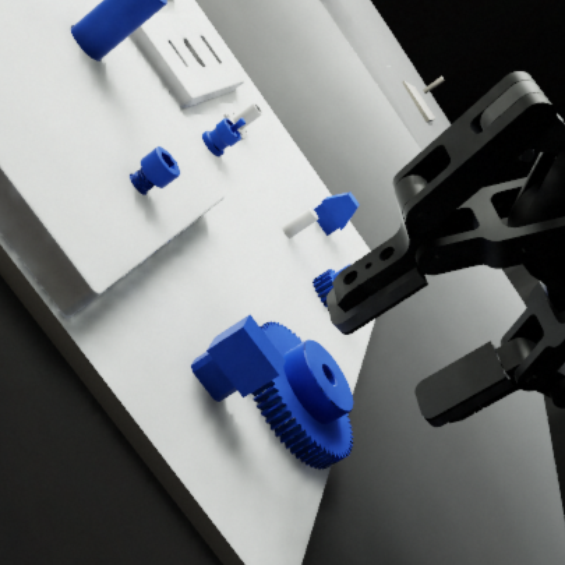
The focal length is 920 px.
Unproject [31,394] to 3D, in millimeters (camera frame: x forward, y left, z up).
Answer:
(244, 67, -30)

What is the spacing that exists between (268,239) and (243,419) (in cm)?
15.4

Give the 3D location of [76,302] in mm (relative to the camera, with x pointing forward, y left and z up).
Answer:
(263, 59, -6)

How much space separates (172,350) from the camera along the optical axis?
310 millimetres

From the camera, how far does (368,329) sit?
1.719ft

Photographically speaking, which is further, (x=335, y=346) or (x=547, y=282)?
(x=335, y=346)

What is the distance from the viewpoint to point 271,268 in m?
0.442

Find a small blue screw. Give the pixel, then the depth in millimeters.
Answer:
(156, 165), 319 millimeters

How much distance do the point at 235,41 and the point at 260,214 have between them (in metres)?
0.243

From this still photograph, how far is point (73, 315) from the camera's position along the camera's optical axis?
0.269m

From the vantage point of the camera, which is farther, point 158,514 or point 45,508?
point 158,514

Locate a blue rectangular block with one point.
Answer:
(229,359)

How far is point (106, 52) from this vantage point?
14.20 inches

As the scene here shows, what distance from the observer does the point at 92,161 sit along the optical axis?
1.008 ft

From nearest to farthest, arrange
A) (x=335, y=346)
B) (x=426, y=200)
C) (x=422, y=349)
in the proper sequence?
(x=426, y=200), (x=335, y=346), (x=422, y=349)

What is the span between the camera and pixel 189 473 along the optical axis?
0.275 metres

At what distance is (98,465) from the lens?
251 mm

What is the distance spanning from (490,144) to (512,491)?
1.270 ft

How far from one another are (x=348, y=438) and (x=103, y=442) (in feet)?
0.455
